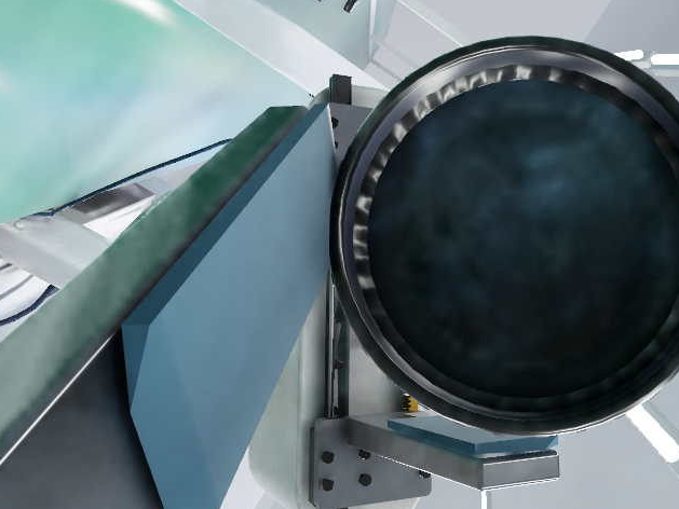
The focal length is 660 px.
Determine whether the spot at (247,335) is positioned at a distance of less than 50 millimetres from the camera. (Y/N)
N
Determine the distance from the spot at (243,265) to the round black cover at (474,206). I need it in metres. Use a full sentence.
The estimated distance from the round black cover at (474,206) to the spot at (243,265) is 0.045 metres.
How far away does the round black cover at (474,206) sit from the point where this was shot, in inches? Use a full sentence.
Along the camera's viewing axis, the round black cover at (474,206) is 3.9 inches out.
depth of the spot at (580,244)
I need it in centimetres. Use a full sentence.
From the viewpoint of this photo, the spot at (580,244) is 9.3 centimetres away.
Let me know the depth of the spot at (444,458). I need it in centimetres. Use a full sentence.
Looking through the camera, the spot at (444,458) is about 14.7 centimetres away.
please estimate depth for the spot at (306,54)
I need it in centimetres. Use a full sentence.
The spot at (306,54) appears at a camera distance of 53.2 centimetres.
